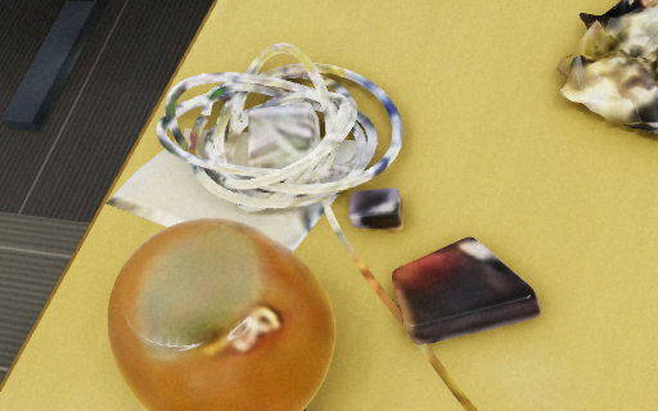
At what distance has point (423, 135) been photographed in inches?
21.66

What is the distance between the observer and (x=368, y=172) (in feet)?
1.718

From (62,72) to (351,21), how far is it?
4.146 feet

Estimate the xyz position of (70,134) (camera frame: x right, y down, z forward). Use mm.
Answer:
(-475, -131, 1702)

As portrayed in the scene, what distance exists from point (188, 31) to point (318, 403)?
1.394m

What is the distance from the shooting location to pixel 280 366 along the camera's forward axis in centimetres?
42.6

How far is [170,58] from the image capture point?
5.726ft

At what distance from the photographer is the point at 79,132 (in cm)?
169.8

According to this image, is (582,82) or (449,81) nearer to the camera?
(582,82)

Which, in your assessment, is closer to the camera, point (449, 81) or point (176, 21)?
point (449, 81)

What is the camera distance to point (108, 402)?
0.507m

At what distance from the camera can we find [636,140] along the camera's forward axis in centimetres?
51.1

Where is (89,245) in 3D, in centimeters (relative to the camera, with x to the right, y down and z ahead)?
(-14.7, 2.5, 56.9)

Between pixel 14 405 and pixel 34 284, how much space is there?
1.057 m

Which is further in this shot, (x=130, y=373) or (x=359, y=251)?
(x=359, y=251)

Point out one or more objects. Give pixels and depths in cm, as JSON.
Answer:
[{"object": "small rectangular block", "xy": [372, 206], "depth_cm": 51.4}, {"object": "brown round pot", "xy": [255, 323], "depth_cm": 41.7}, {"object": "dark flat block", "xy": [463, 271], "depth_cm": 48.0}]

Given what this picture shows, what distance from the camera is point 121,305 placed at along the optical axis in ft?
1.428

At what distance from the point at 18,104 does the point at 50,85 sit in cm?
6.9
